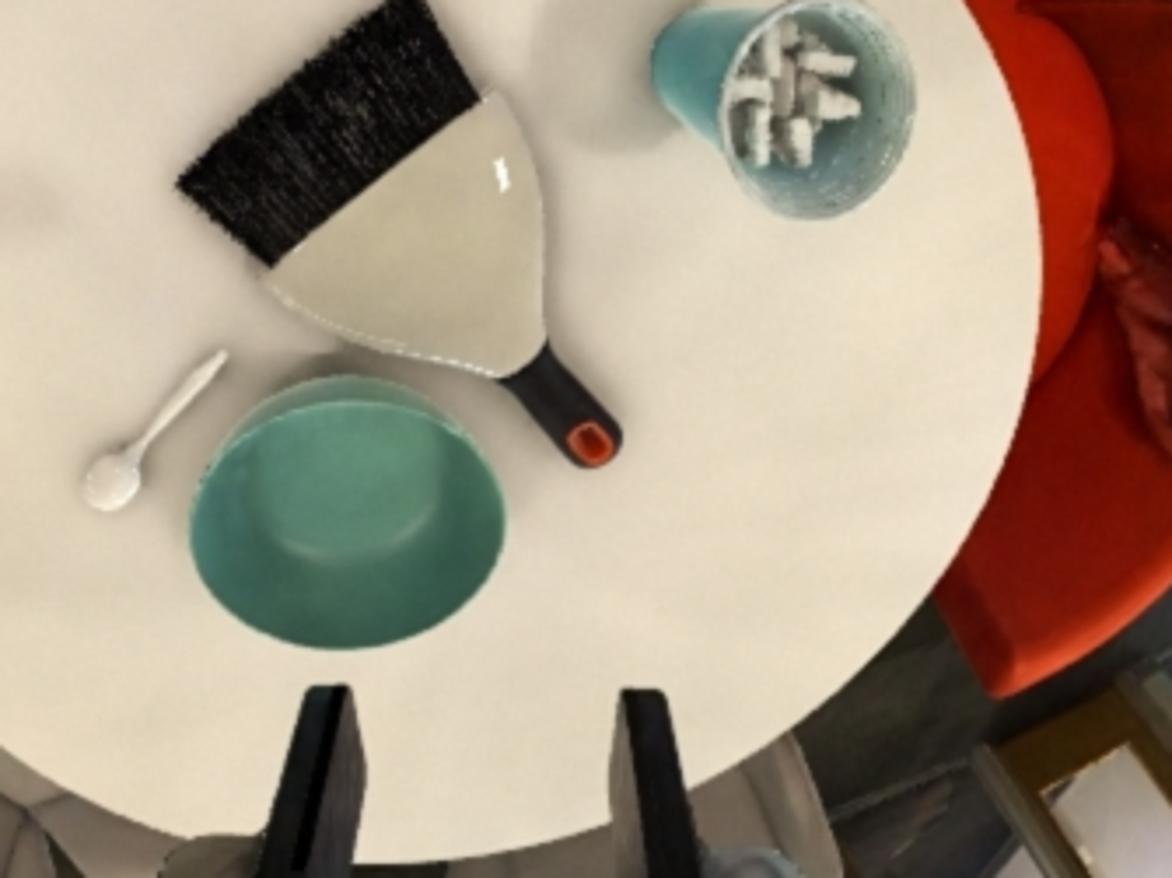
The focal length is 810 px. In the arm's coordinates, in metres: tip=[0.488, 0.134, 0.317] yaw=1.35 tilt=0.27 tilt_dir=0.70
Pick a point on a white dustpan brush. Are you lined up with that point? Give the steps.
White dustpan brush: at (439, 211)
Where the gripper would land: (363, 179)
Gap right in the picture ≈ 0.034 m
Gap up in the picture ≈ -0.017 m
Picture right, in the arm's axes = (cos(yaw), sin(yaw)) = (cos(1.35), sin(1.35)) = (0.219, 0.976)
Picture up, in the arm's axes = (-sin(yaw), cos(yaw)) = (-0.976, 0.219)
Move = gap right × picture right + gap up × picture up = 0.034 × (0.219, 0.976) + (-0.017) × (-0.976, 0.219) = (0.024, 0.029) m
Goal = tip + move = (0.488, 0.134) + (0.024, 0.029) = (0.512, 0.163) m
Distance to move = √(0.024² + 0.029²) = 0.038 m
Lined up (within 0.02 m)? 0.038 ≥ 0.02, so no
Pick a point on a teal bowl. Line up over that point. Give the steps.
Teal bowl: at (313, 526)
Where the gripper would land: (363, 179)
Gap right in the picture ≈ -0.050 m
Gap up in the picture ≈ -0.215 m
Picture right, in the arm's axes = (cos(yaw), sin(yaw)) = (cos(1.35), sin(1.35)) = (0.219, 0.976)
Picture up, in the arm's axes = (-sin(yaw), cos(yaw)) = (-0.976, 0.219)
Move = gap right × picture right + gap up × picture up = -0.050 × (0.219, 0.976) + (-0.215) × (-0.976, 0.219) = (0.199, -0.096) m
Goal = tip + move = (0.488, 0.134) + (0.199, -0.096) = (0.687, 0.038) m
Distance to move = √(0.199² + (-0.096)²) = 0.221 m
Lined up before the move (within 0.02 m)? 0.221 ≥ 0.02, so no
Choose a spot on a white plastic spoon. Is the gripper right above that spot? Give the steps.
White plastic spoon: at (120, 484)
Where the gripper would land: (363, 179)
Gap right in the picture ≈ -0.157 m
Gap up in the picture ≈ -0.159 m
Picture right, in the arm's axes = (cos(yaw), sin(yaw)) = (cos(1.35), sin(1.35)) = (0.219, 0.976)
Picture up, in the arm's axes = (-sin(yaw), cos(yaw)) = (-0.976, 0.219)
Move = gap right × picture right + gap up × picture up = -0.157 × (0.219, 0.976) + (-0.159) × (-0.976, 0.219) = (0.121, -0.188) m
Goal = tip + move = (0.488, 0.134) + (0.121, -0.188) = (0.609, -0.054) m
Distance to move = √(0.121² + (-0.188)²) = 0.224 m
Lined up (within 0.02 m)? 0.224 ≥ 0.02, so no
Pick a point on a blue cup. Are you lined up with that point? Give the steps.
Blue cup: at (862, 145)
Where the gripper would land: (363, 179)
Gap right in the picture ≈ 0.214 m
Gap up in the picture ≈ 0.030 m
Picture right, in the arm's axes = (cos(yaw), sin(yaw)) = (cos(1.35), sin(1.35)) = (0.219, 0.976)
Picture up, in the arm's axes = (-sin(yaw), cos(yaw)) = (-0.976, 0.219)
Move = gap right × picture right + gap up × picture up = 0.214 × (0.219, 0.976) + 0.030 × (-0.976, 0.219) = (0.018, 0.215) m
Goal = tip + move = (0.488, 0.134) + (0.018, 0.215) = (0.506, 0.349) m
Distance to move = √(0.018² + 0.215²) = 0.216 m
Lined up (within 0.02 m)? 0.216 ≥ 0.02, so no
